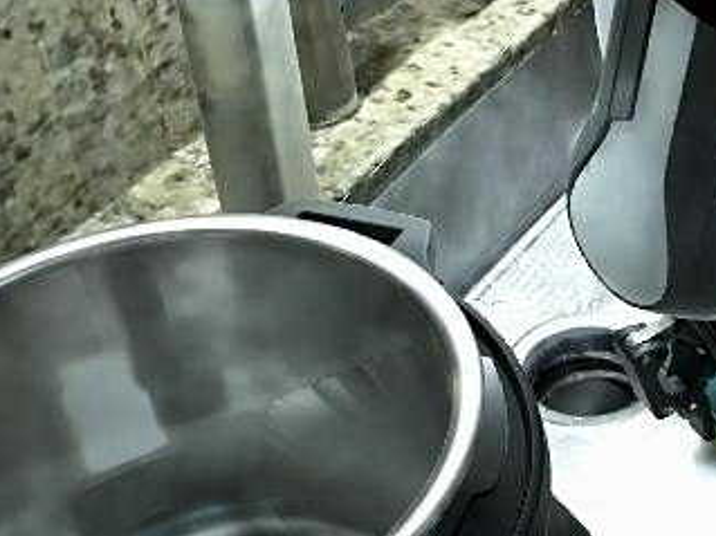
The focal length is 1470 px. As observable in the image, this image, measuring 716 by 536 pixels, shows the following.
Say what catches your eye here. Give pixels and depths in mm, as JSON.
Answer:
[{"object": "soap bottle", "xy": [223, 28], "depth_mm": 748}, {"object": "faucet", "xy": [322, 10], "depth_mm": 918}]

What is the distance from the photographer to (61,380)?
52.4 centimetres

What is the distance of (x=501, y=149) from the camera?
3.408ft

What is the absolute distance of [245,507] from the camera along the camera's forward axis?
576mm

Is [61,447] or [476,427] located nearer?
[476,427]

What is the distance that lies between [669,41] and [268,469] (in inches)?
8.71

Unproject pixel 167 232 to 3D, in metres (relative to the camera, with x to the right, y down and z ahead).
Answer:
(-0.063, -0.012, 0.505)

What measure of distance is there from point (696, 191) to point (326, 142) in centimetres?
40.9

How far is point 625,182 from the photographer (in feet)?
1.935

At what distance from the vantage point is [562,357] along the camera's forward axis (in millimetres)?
1020

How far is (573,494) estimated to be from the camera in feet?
2.886

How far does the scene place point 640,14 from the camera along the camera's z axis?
1.767ft

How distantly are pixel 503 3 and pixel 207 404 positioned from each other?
1.930 feet

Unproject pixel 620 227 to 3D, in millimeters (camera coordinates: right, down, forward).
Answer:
(108, -17, 601)

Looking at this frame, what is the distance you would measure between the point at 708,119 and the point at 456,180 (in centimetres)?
46.4

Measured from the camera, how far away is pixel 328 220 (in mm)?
540
